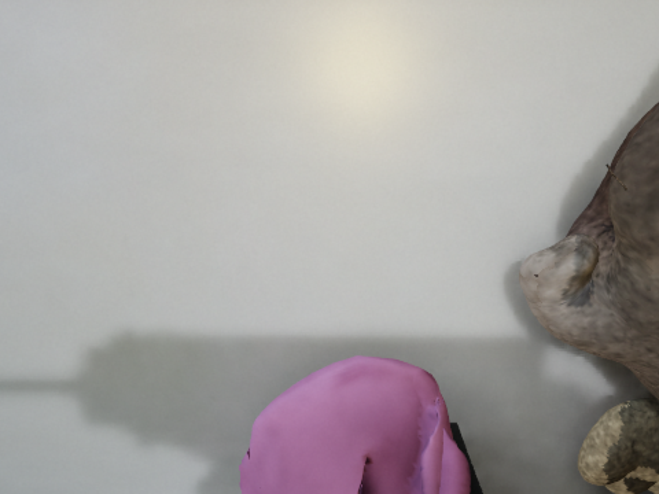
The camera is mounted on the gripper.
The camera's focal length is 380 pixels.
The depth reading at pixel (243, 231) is 5.6 inches.
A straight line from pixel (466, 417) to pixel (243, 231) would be 4.5 inches long.
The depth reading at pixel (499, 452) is 5.8 inches.
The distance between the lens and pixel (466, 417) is 5.7 inches.
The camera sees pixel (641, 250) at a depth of 3.5 inches.
